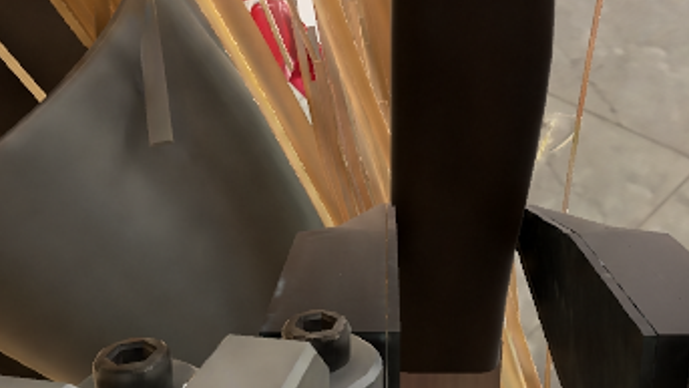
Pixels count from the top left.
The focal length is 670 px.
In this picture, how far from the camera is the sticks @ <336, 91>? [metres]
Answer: 0.145 m
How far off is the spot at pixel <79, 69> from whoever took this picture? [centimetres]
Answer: 14.6 cm
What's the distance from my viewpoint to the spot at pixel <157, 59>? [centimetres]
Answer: 15.6 cm
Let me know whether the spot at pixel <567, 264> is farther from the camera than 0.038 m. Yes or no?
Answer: Yes
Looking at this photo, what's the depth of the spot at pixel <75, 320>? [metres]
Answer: 0.171 m
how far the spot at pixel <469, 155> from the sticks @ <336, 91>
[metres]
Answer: 0.052 m
